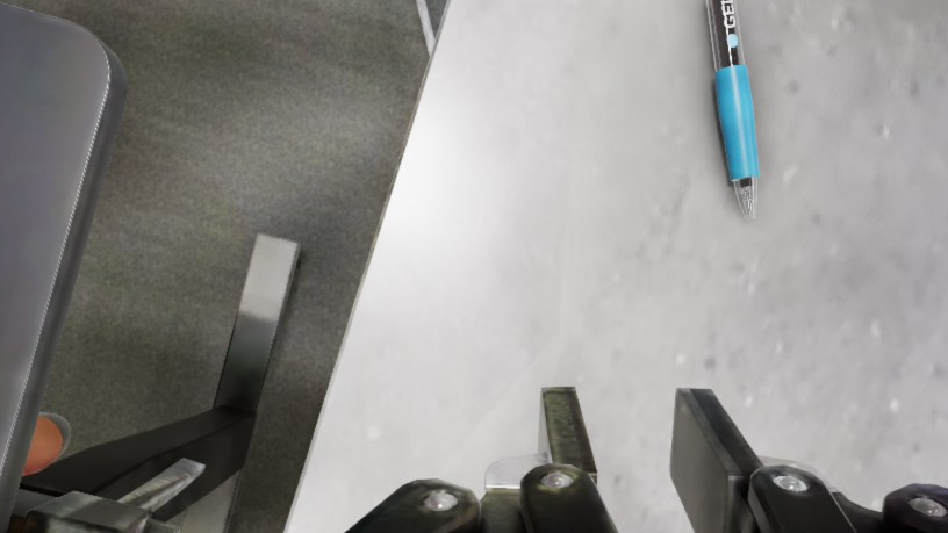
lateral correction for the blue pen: right
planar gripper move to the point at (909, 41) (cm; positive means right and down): [+13, -8]
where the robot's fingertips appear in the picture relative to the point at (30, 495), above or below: above
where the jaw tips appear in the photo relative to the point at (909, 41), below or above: below
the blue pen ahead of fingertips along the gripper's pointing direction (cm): 13
